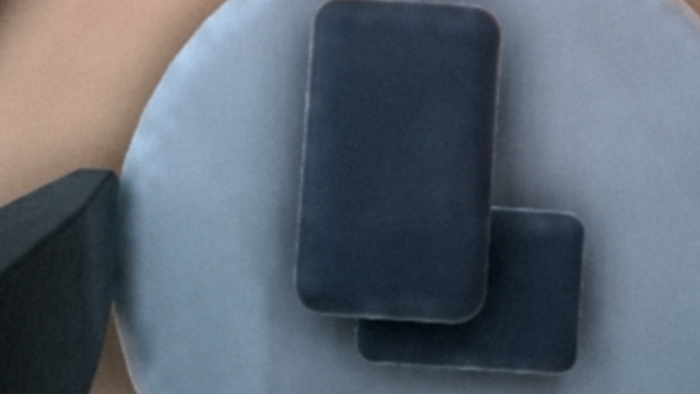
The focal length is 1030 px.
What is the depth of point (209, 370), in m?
0.105
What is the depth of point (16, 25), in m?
0.118
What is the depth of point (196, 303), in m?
0.105
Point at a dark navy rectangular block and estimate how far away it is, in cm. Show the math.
Position in the image: (403, 219)
Opposite edges: (432, 367), (455, 3)
Span in the image = sqrt((455 - 432)**2 + (367 - 3)**2) = 365 px
Physical span ~ 3.5 cm
Distance = focal length * physical span / span in the image = 1030 * 3.5 / 365 = 9.9 cm
